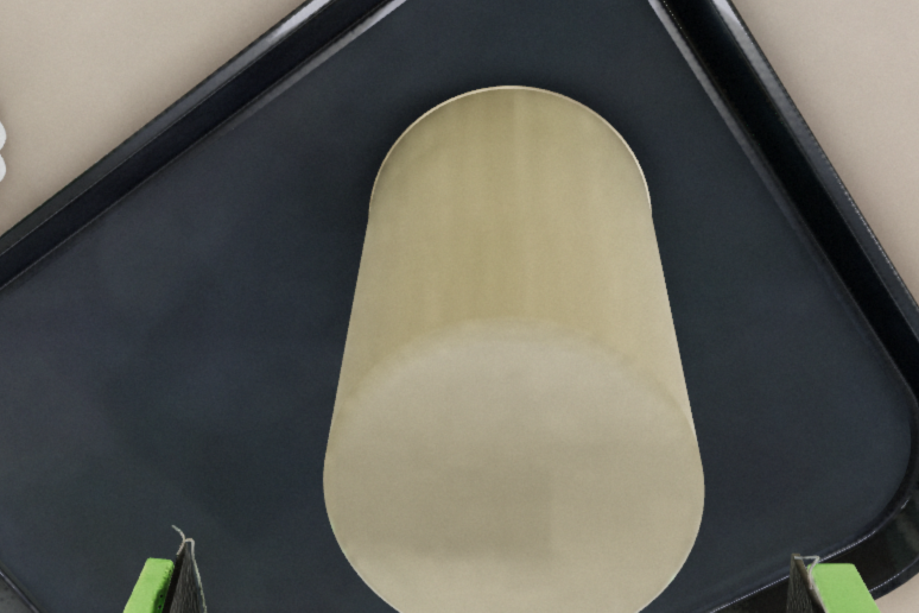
the move, not forward, that aims the claw at the beige cup @ (540, 491)? right 1 cm, up 0 cm
How far does the spot at pixel (347, 520) sit from the gripper fingertips? roughly 3 cm
Give the two-axis move, ignoring depth, that centers the gripper on the spot at pixel (443, 333). left 1 cm, up 3 cm
